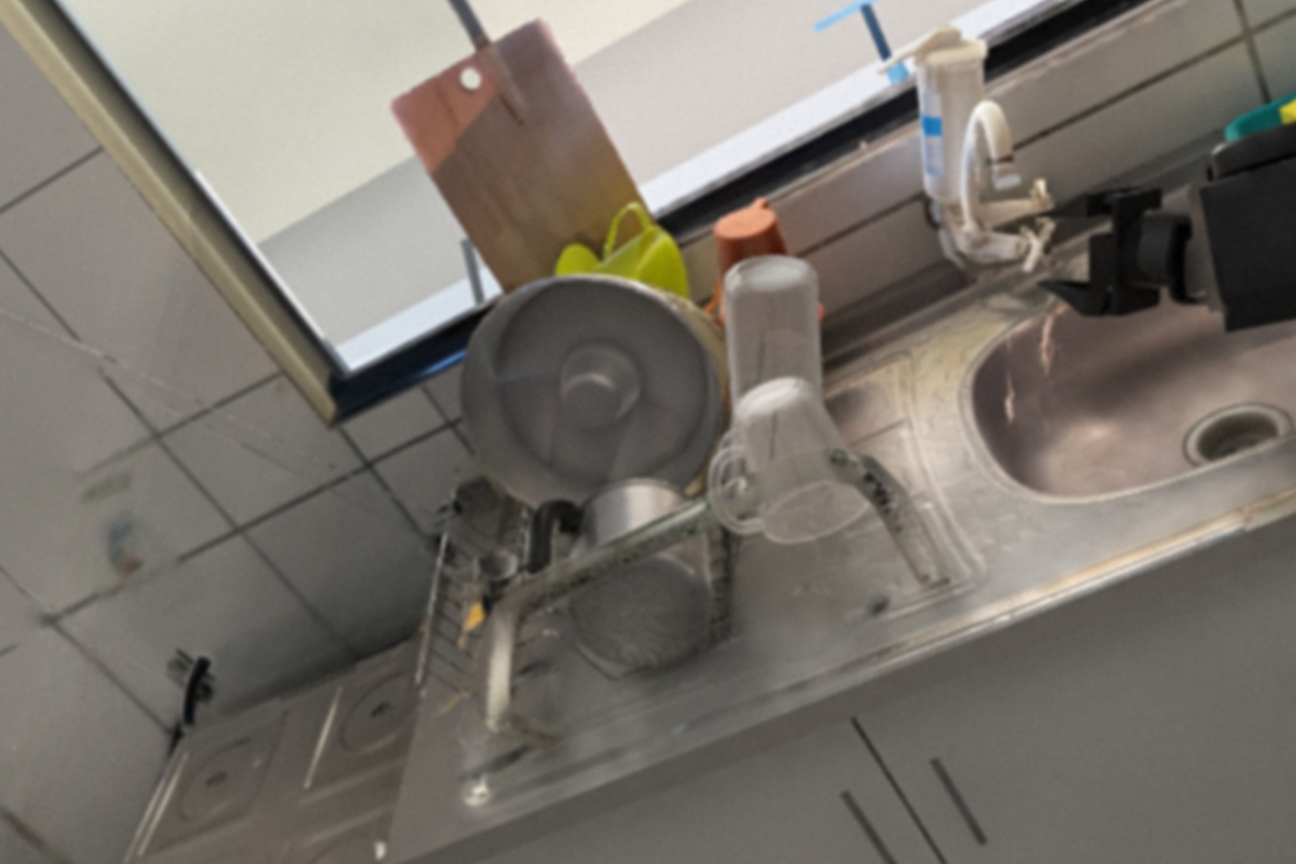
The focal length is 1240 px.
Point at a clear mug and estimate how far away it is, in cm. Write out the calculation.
Position in the image: (817, 504)
Opposite edges: (741, 400), (810, 538)
Size in the image = sqrt((810 - 741)**2 + (538 - 400)**2) = 154 px
Physical size ~ 11.4 cm
Depth = focal length * physical size / size in the image = 1240 * 11.4 / 154 = 91.8 cm
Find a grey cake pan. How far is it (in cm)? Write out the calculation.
Position in the image: (608, 346)
Opposite edges: (460, 406), (714, 369)
Size in the image = sqrt((714 - 460)**2 + (406 - 369)**2) = 257 px
Physical size ~ 23.6 cm
Depth = focal length * physical size / size in the image = 1240 * 23.6 / 257 = 113.9 cm
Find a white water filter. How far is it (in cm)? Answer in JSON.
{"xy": [942, 117], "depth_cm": 114.3}
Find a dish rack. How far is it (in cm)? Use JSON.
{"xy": [698, 519], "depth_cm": 94.0}
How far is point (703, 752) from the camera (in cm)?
96.4
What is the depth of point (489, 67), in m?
1.23
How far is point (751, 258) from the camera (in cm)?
108.3
